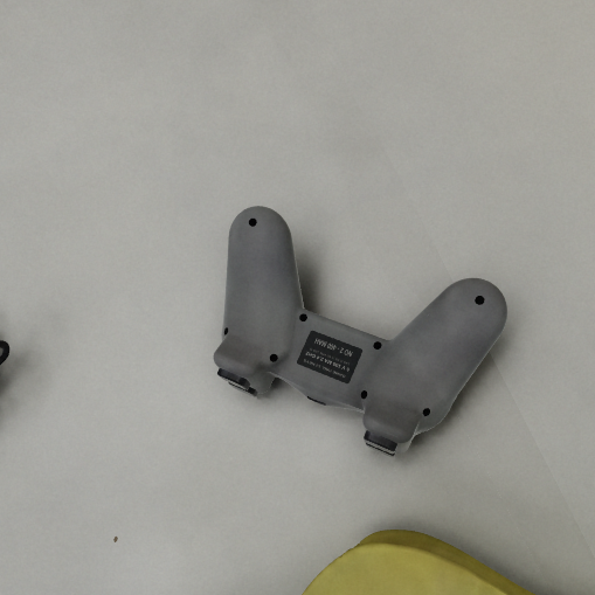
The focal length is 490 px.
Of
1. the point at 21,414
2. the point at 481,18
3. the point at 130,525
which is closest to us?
the point at 130,525

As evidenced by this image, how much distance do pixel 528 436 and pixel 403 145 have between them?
0.19 meters

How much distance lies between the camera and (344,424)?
0.850 ft

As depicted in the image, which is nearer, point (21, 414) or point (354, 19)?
point (21, 414)

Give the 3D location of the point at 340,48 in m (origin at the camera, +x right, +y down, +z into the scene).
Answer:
(0.031, -0.167, 0.349)

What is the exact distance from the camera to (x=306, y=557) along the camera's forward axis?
0.785 feet

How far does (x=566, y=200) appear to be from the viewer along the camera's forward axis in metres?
0.28

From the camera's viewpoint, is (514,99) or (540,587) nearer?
(540,587)

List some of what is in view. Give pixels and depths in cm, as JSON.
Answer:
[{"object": "grey game controller", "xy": [469, 317], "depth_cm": 21.8}]

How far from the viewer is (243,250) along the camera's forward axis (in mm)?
257

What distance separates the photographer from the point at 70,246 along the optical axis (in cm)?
33.8

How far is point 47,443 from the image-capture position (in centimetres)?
29.2

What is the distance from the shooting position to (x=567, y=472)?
22.7cm

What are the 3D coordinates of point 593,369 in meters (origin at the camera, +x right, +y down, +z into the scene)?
(0.156, 0.038, 0.242)

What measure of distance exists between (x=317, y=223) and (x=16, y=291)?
0.20 metres

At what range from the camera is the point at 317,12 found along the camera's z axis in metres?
0.36

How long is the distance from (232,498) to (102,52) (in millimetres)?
336

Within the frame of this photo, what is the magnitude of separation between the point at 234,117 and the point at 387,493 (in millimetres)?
261
